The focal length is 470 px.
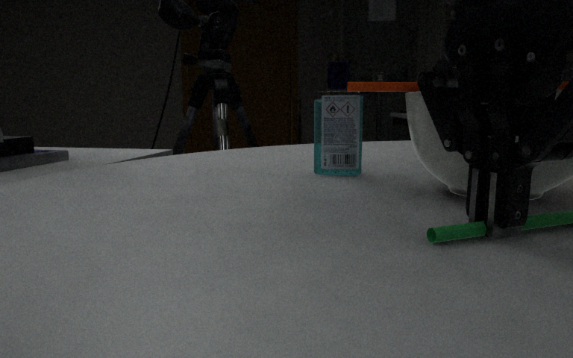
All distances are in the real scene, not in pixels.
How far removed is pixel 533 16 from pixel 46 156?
575mm

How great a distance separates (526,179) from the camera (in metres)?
0.25

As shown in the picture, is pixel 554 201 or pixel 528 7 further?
pixel 554 201

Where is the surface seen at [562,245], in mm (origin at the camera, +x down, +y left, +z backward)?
(35, -146, -248)

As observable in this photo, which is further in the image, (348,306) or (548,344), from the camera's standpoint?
(348,306)

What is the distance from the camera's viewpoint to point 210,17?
99.1 centimetres

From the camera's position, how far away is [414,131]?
37.6cm

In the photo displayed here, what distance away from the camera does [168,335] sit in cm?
15.3

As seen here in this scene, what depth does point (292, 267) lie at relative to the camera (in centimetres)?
21.5

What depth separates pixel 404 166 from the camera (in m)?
0.55

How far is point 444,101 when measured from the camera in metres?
0.29

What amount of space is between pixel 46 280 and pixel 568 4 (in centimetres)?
26.0

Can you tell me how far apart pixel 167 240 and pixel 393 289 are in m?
0.13

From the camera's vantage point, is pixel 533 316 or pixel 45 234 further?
pixel 45 234

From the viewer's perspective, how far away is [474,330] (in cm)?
15.6

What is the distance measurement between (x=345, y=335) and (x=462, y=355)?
1.41 inches

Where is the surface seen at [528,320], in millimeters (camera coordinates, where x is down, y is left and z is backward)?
(49, -84, -163)
